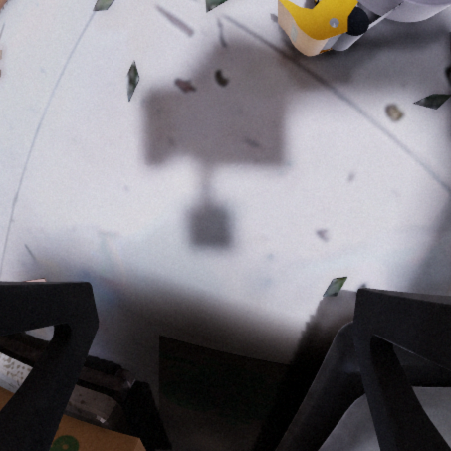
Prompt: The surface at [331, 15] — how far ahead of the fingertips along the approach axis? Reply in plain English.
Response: Moving straight along its axis, the tool tip reaches the level of the surface at [331, 15] after 12.9 centimeters.

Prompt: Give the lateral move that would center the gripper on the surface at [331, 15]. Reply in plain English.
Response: The left/right displacement of the surface at [331, 15] relative to the tool tip is 5.7 centimeters right.

